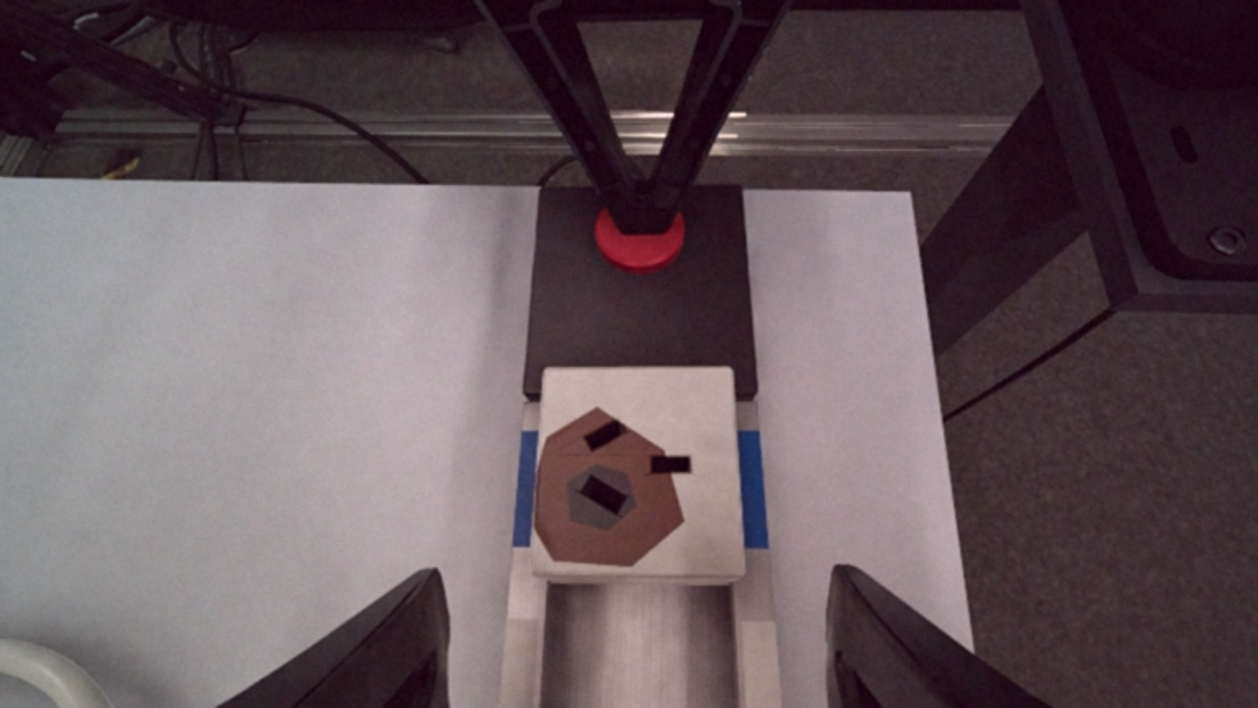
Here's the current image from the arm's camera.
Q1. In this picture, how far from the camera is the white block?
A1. approx. 12 centimetres

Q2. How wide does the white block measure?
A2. approx. 4 centimetres

